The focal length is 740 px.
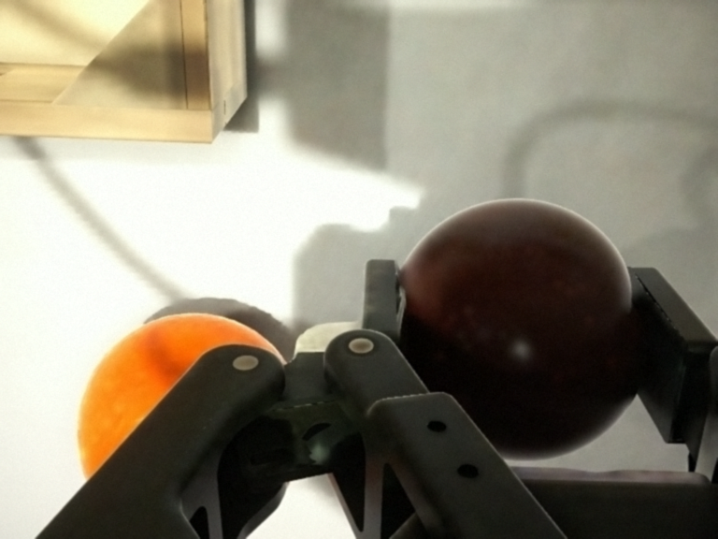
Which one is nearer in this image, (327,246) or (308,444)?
(308,444)

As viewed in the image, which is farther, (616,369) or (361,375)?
(616,369)

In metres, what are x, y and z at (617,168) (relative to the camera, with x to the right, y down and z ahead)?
(0.084, -0.032, 0.240)

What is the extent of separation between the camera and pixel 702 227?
0.248 m

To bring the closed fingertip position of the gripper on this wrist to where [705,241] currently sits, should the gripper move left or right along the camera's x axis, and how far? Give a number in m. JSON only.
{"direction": "right", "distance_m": 0.083}

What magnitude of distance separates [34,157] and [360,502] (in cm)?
17.9

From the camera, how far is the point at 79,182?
0.810 ft

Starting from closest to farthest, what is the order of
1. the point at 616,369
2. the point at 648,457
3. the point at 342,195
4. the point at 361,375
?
the point at 361,375
the point at 616,369
the point at 342,195
the point at 648,457

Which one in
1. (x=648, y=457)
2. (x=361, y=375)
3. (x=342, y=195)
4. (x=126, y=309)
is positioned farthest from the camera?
(x=648, y=457)

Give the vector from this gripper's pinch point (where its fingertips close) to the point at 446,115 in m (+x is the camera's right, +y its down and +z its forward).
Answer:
(-0.006, -0.054, 0.063)

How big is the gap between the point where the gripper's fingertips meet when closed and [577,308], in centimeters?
4.0

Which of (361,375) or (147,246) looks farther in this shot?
(147,246)

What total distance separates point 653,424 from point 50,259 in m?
0.229

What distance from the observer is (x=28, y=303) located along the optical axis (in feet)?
0.877

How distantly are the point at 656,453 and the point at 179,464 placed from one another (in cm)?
24.3

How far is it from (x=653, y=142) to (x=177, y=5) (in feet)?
0.498

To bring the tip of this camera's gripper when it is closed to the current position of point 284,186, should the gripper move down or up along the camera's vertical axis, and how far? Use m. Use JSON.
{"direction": "up", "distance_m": 0.033}

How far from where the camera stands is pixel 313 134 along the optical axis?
0.238 m

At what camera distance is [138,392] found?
21.3cm

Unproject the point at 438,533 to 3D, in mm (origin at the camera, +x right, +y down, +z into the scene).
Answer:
(9, 29, 82)

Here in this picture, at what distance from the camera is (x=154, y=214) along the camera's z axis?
25.1cm

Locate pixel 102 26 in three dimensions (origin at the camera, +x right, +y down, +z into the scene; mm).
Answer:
(-76, -72, 220)

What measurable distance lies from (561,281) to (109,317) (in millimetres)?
187

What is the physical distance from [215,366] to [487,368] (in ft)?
0.158

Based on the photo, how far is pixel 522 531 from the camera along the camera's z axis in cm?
7.9

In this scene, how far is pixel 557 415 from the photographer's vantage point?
0.134 meters

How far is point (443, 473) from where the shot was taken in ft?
0.285
